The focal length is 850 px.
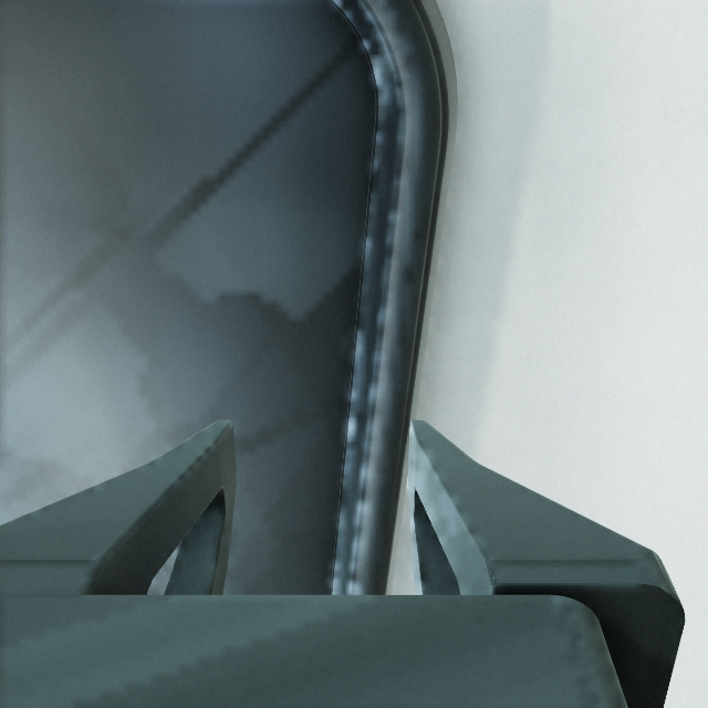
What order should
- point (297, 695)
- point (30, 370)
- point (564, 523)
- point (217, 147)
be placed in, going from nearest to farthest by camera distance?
point (297, 695), point (564, 523), point (217, 147), point (30, 370)

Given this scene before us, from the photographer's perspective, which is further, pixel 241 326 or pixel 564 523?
pixel 241 326

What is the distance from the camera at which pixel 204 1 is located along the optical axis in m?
0.193

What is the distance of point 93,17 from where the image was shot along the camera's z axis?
7.88 inches

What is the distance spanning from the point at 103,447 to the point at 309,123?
0.121 m

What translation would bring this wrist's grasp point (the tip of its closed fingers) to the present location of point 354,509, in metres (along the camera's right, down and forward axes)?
(0.006, 0.024, 0.066)

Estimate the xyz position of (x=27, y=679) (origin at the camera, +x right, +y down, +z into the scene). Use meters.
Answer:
(-0.030, 0.030, 0.079)

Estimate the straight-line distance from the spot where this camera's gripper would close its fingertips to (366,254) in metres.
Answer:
0.062

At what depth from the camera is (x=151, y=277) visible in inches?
8.99

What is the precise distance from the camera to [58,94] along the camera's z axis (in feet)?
0.691

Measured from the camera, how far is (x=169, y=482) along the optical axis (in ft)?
0.386

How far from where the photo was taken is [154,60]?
7.93 inches

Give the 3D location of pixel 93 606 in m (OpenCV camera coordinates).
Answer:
(-0.025, 0.025, 0.083)

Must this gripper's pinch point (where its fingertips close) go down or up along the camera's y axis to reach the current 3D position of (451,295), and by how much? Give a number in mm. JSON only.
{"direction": "up", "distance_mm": 34}

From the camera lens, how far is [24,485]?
27.3 cm

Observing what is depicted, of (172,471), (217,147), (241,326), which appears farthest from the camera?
(241,326)

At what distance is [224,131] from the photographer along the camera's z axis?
0.674 feet

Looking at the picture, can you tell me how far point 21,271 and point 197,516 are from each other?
0.441 feet

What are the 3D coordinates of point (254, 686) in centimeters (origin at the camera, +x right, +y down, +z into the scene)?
(-0.9, 3.1, 7.8)

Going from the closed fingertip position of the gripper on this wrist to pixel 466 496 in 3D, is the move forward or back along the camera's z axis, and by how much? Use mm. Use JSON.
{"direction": "back", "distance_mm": 54}

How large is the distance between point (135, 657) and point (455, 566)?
1.74 inches

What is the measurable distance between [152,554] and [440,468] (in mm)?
43

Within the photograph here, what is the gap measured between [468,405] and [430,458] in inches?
4.23

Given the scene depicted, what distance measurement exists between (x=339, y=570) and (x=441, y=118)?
13.9 cm

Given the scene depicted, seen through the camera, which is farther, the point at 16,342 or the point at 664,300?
the point at 16,342

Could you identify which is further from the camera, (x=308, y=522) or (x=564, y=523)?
(x=308, y=522)

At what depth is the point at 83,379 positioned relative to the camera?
0.249 metres
